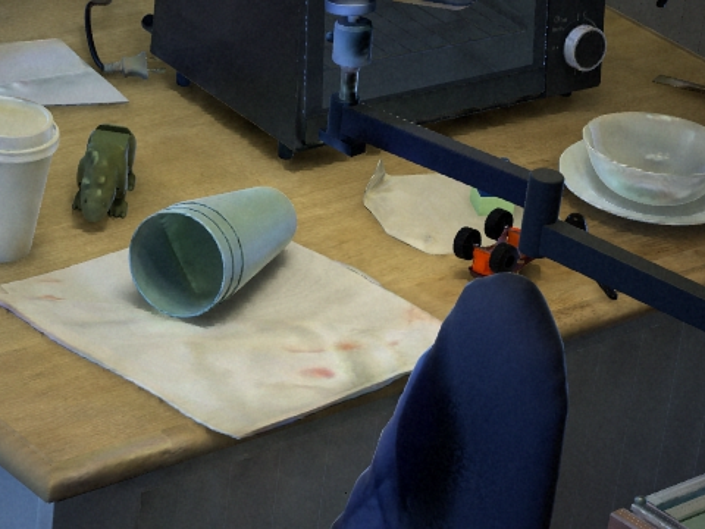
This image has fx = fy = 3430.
> Report the depth value at the white lidded cup seen at 19,188.
a) 1.70 metres
b) 2.78 metres
c) 0.64 metres
d) 1.04 metres
b) 2.78 metres
> From where this photo was taken, how far away is the white bowl seen at 632,144?
a) 3.12 metres
b) 5.28 metres
c) 8.95 metres
d) 15.15 metres
a) 3.12 metres
> Depth order question: does point 328,36 come after point 425,271 going away from the camera?
a) Yes
b) No
b) No
